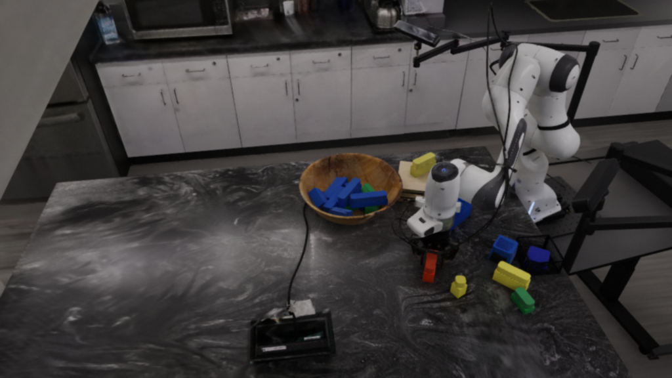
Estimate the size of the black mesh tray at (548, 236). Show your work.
Actual size ≈ 12.5 cm
Opposite edges: (538, 235), (541, 274)
Apparent size = √((541 - 538)² + (274 - 235)²) = 39 px
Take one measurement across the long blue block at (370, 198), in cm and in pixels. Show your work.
Actual size ≈ 12.7 cm
Opposite edges: (349, 201), (387, 197)
Apparent size = √((387 - 349)² + (201 - 197)²) = 38 px
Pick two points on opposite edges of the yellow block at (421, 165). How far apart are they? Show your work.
Actual size ≈ 9.9 cm
Opposite edges: (410, 171), (434, 159)
Apparent size = √((434 - 410)² + (171 - 159)²) = 27 px
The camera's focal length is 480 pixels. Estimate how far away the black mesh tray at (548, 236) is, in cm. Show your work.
Distance from the camera = focal length · actual size / apparent size = 480 · 12.5 / 39 = 153.8 cm
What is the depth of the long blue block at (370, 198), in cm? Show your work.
Distance from the camera = focal length · actual size / apparent size = 480 · 12.7 / 38 = 160.4 cm
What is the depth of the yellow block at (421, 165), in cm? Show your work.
Distance from the camera = focal length · actual size / apparent size = 480 · 9.9 / 27 = 176.0 cm
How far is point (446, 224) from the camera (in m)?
1.298
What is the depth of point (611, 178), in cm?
98.0
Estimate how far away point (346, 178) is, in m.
1.744
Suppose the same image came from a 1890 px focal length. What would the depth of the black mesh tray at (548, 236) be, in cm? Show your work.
Distance from the camera = focal length · actual size / apparent size = 1890 · 12.5 / 39 = 605.8 cm
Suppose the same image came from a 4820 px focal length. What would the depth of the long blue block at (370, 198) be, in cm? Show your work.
Distance from the camera = focal length · actual size / apparent size = 4820 · 12.7 / 38 = 1610.9 cm
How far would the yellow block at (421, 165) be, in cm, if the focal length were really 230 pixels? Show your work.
Distance from the camera = focal length · actual size / apparent size = 230 · 9.9 / 27 = 84.3 cm
